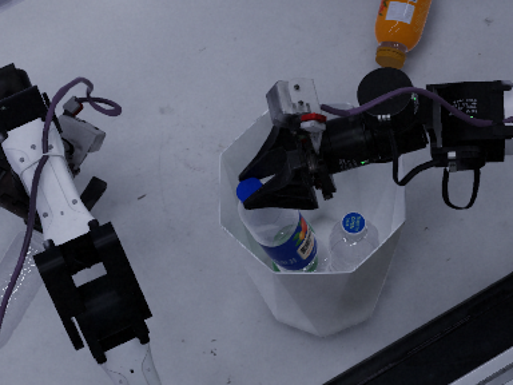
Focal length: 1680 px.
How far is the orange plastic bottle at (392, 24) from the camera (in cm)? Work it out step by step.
Physical size ≈ 6.3 cm
Endpoints: (375, 22), (422, 30)
Size in the image = √((422 − 375)² + (30 − 22)²) = 48 px
Distance from the camera = focal length × physical size / size in the image = 1680 × 6.3 / 48 = 220.5 cm
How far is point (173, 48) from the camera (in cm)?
232.5
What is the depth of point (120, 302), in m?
1.782
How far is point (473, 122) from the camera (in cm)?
170.5
